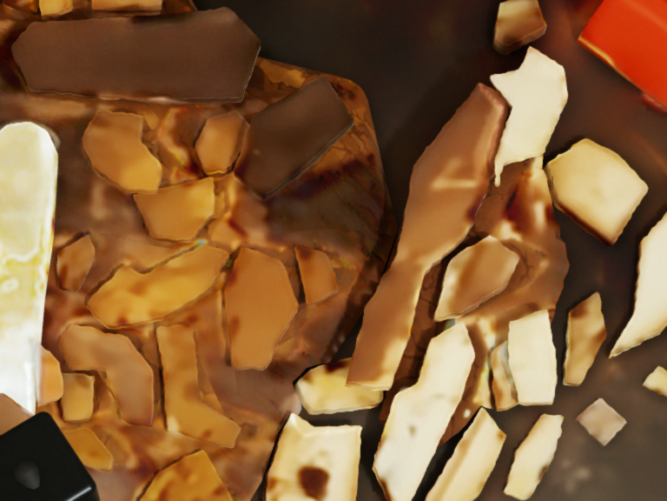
<question>What depth would a depth sensor at the camera report for the cream-white slab @ (439, 384)? A rough figure will do.</question>
<answer>1.16 meters</answer>
<question>Distance of the golden-orange shard @ (150, 294) from camera < 3 meters? Yes or no?</question>
<answer>yes</answer>
<question>How far away does the surface at (459, 194) sit from the point where this was shot? A rough figure will do.</question>
<answer>1.18 meters</answer>
